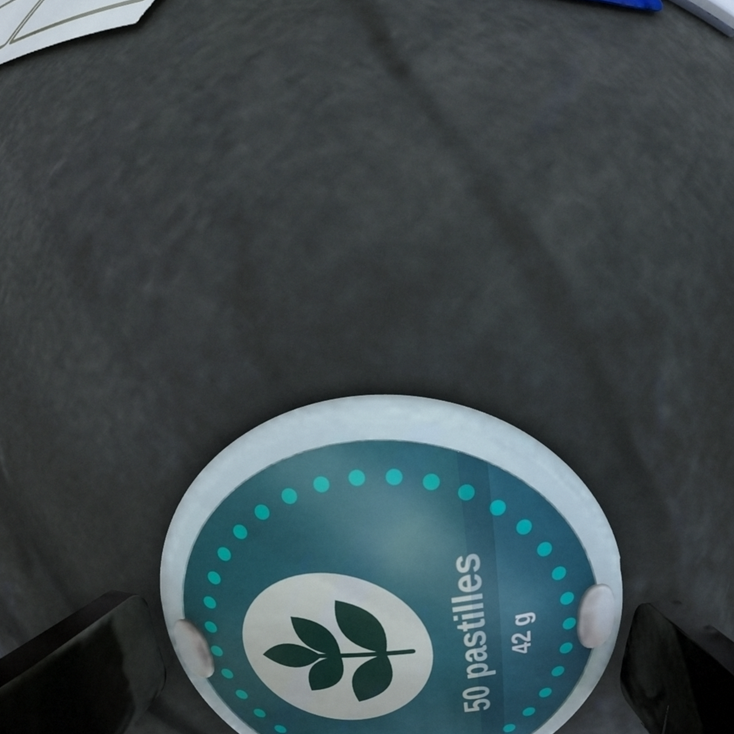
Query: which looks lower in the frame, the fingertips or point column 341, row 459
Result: The fingertips are lower in the frame.
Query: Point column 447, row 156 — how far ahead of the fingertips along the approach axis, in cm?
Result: Around 0.6 cm forward.
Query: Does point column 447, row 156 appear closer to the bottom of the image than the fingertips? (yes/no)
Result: No.
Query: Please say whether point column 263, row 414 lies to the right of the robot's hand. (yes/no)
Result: No.
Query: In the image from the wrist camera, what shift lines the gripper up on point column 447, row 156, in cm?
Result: Slide 1.2 cm to the right and 9.4 cm up.
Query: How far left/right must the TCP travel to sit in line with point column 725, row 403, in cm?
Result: Roughly 7.6 cm to the right.
